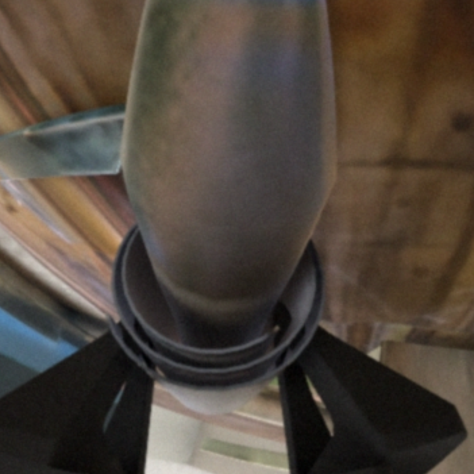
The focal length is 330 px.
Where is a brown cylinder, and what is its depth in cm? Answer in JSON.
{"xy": [231, 34], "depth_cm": 2.9}
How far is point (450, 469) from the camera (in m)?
0.182
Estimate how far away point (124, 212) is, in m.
0.231
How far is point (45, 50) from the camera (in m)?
0.126
